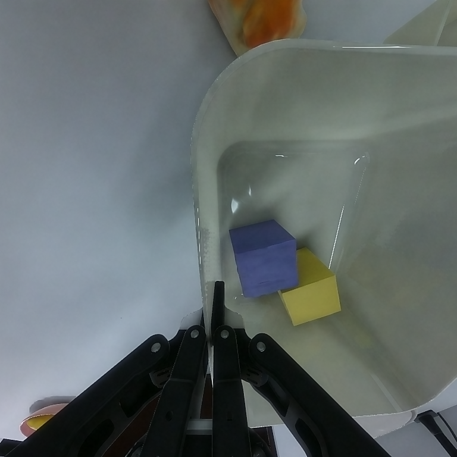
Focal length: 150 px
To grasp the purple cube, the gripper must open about 6.1 cm.
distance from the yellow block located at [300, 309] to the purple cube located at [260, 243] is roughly 10.0 cm
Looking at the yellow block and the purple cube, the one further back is the yellow block.
